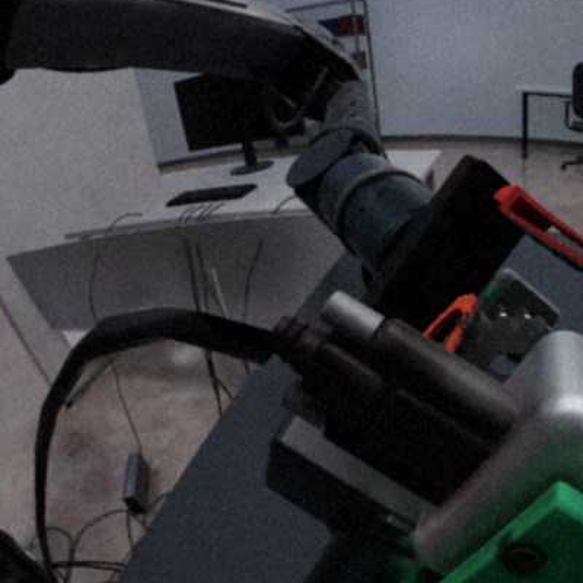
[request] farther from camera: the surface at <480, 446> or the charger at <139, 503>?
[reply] The charger at <139, 503>.
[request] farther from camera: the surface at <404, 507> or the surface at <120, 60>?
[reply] The surface at <120, 60>.
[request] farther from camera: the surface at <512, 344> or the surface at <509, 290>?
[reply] The surface at <509, 290>.
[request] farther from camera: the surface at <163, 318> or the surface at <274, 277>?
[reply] The surface at <274, 277>.
